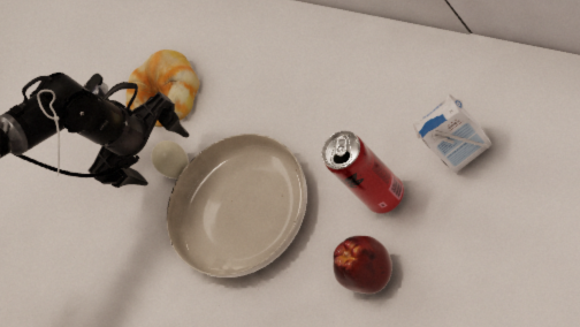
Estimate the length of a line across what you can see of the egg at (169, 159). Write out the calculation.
Actual size ≈ 5.2 cm
Edge pixels: (154, 147), (183, 169)
Apparent size = √((183 − 154)² + (169 − 147)²) = 36 px
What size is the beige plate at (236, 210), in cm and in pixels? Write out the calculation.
Actual size ≈ 20.6 cm
Edge pixels: (182, 260), (290, 152)
Apparent size = √((290 − 182)² + (260 − 152)²) = 153 px
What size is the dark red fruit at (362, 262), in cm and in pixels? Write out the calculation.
Actual size ≈ 7.5 cm
Edge pixels: (362, 236), (362, 293)
Apparent size = 293 − 236 = 57 px
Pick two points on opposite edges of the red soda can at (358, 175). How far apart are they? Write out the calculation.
Actual size ≈ 5.7 cm
Edge pixels: (347, 187), (378, 156)
Apparent size = √((378 − 347)² + (187 − 156)²) = 44 px
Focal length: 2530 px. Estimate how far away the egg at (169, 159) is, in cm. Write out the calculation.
Distance from the camera = focal length × actual size ÷ apparent size = 2530 × 5.2 ÷ 36 = 365.4 cm
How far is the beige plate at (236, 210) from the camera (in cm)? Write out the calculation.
Distance from the camera = focal length × actual size ÷ apparent size = 2530 × 20.6 ÷ 153 = 340.6 cm
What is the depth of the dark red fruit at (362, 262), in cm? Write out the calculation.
Distance from the camera = focal length × actual size ÷ apparent size = 2530 × 7.5 ÷ 57 = 332.9 cm
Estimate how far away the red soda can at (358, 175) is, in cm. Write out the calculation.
Distance from the camera = focal length × actual size ÷ apparent size = 2530 × 5.7 ÷ 44 = 327.8 cm
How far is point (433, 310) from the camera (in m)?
3.252
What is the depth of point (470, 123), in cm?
327.5
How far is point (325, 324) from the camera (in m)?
3.307
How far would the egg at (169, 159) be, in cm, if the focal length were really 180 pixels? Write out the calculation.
Distance from the camera = focal length × actual size ÷ apparent size = 180 × 5.2 ÷ 36 = 26.0 cm
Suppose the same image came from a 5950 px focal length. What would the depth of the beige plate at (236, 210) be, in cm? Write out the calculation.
Distance from the camera = focal length × actual size ÷ apparent size = 5950 × 20.6 ÷ 153 = 801.1 cm
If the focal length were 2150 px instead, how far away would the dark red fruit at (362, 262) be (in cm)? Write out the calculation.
Distance from the camera = focal length × actual size ÷ apparent size = 2150 × 7.5 ÷ 57 = 282.9 cm
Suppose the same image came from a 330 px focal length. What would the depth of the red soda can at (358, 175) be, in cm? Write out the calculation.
Distance from the camera = focal length × actual size ÷ apparent size = 330 × 5.7 ÷ 44 = 42.8 cm
